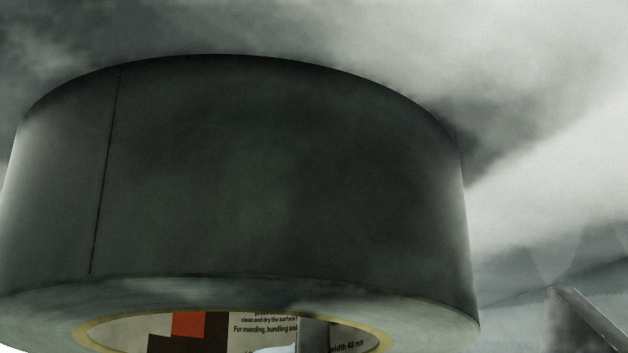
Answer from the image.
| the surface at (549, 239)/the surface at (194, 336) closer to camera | the surface at (194, 336) |
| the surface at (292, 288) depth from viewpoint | 4.5 inches |
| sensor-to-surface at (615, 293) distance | 10.0 inches |
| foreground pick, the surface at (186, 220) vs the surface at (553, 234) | the surface at (186, 220) |
